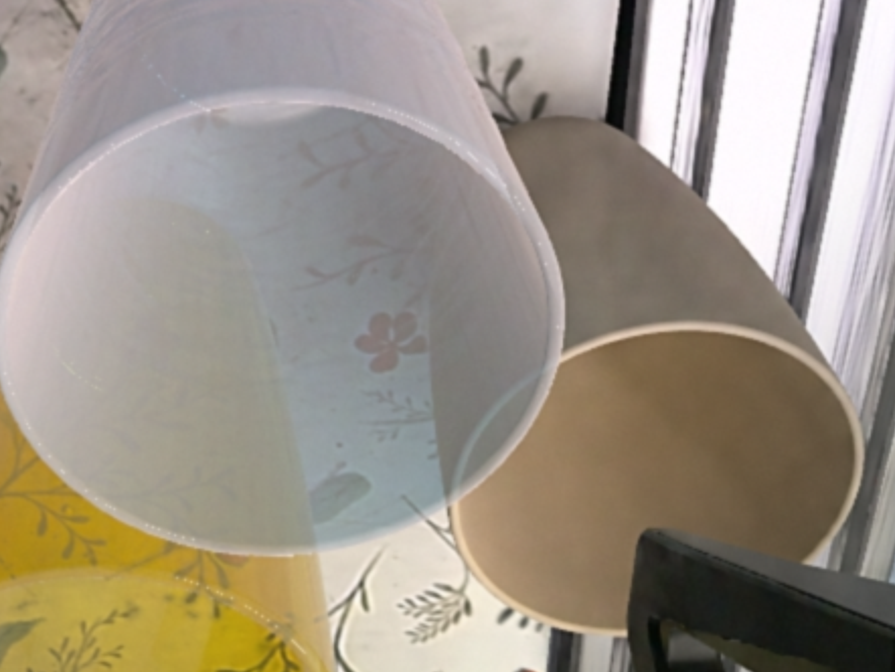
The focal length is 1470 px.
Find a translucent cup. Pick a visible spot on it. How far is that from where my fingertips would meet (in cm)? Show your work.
Where the fingertips would meet: at (255, 583), depth ≈ 18.0 cm
Translucent cup: at (274, 98), depth ≈ 19.3 cm
Forward = object depth − fingertip depth = 19.3 − 18.0 = 1.3 cm
Right of the fingertips ≈ 0.3 cm
Down from the fingertips ≈ -6.1 cm
Distance = √(forward² + right² + down²) = √(1.3² + 0.3² + (-6.1)²) = 6.2 cm
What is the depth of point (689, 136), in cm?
36.3
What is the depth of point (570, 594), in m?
0.303
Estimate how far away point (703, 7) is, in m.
0.345
